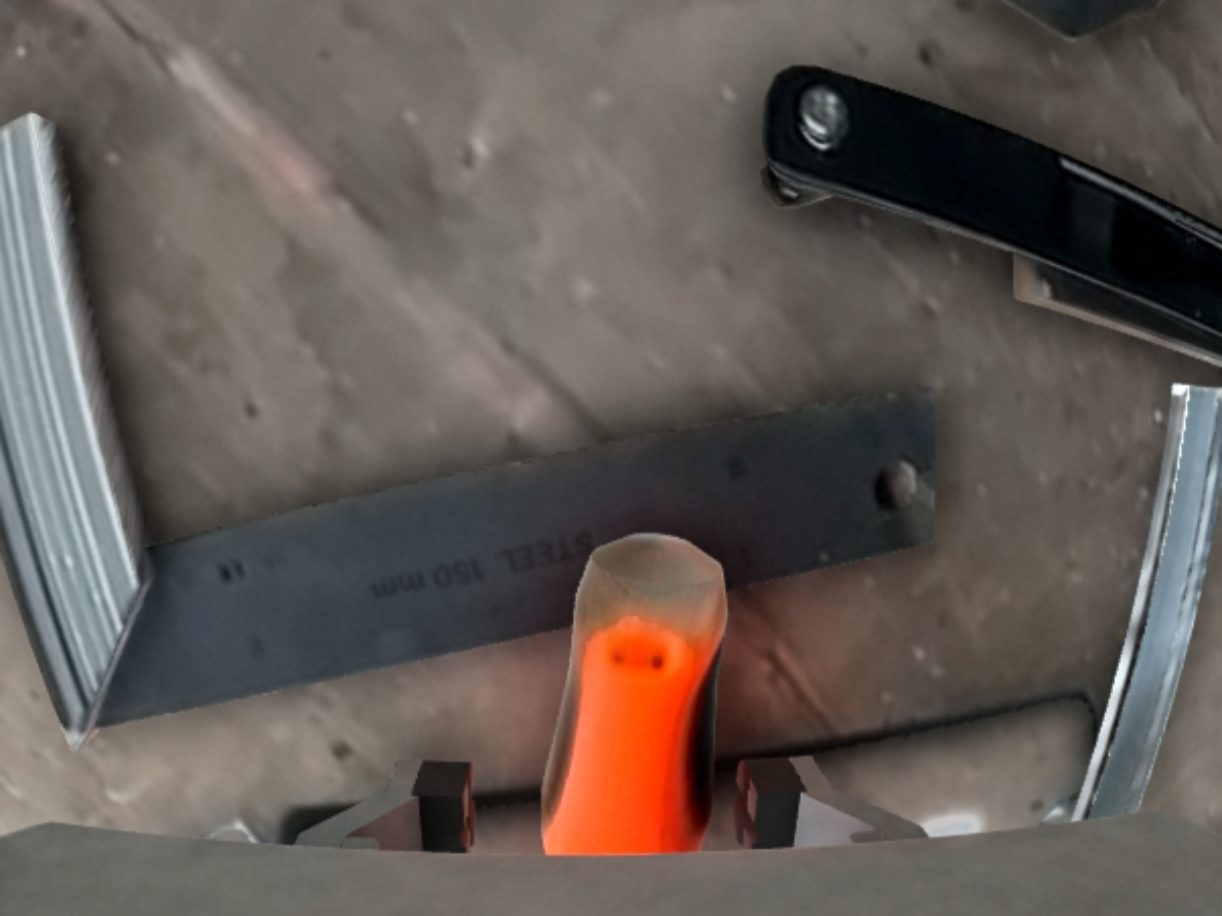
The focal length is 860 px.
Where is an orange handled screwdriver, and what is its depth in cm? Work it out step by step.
Location: (629, 762)
Edges: (563, 691), (717, 702)
Size in pixels = √((717 - 563)² + (702 - 691)²) = 154 px
Real size ≈ 2.7 cm
Depth = focal length × real size / size in pixels = 860 × 2.7 / 154 = 15.1 cm
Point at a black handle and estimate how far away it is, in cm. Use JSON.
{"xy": [925, 146], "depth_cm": 13.3}
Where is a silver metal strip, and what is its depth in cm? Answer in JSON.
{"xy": [1168, 617], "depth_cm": 17.2}
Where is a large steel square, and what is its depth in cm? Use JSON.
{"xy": [15, 215], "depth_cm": 13.7}
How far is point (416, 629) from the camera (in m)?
0.166
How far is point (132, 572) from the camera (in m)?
0.155
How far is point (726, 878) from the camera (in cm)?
10.7
